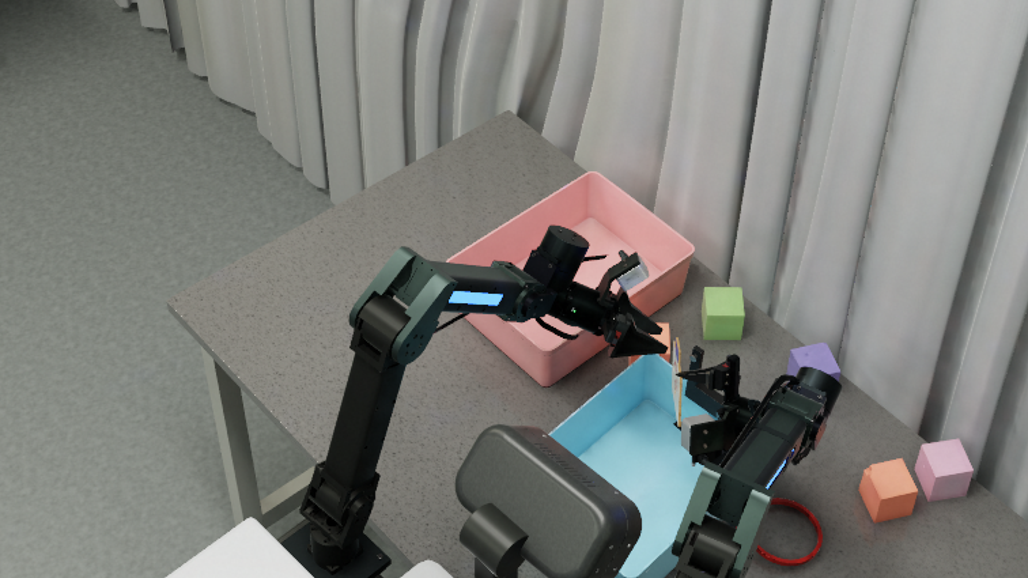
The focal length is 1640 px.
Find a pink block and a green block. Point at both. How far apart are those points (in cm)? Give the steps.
Pink block: at (945, 468), depth ~ 239.9 cm
Green block: at (720, 318), depth ~ 260.3 cm
Gap in the image plane ~ 37.4 cm
Depth gap = 260.3 - 239.9 = 20.4 cm
Total distance = sqrt(gap in the image plane**2 + depth gap**2) = sqrt(37.4**2 + 20.4**2) = 42.6 cm
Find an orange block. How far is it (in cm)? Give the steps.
Position in the image: (891, 493)
Edge pixels: (875, 463), (900, 516)
Apparent size = sqrt((900 - 875)**2 + (516 - 463)**2) = 59 px
True size ~ 8.6 cm
Depth = focal length * true size / apparent size = 1640 * 8.6 / 59 = 239.1 cm
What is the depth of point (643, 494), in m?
2.41
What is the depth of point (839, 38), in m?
2.26
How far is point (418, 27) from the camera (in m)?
3.25
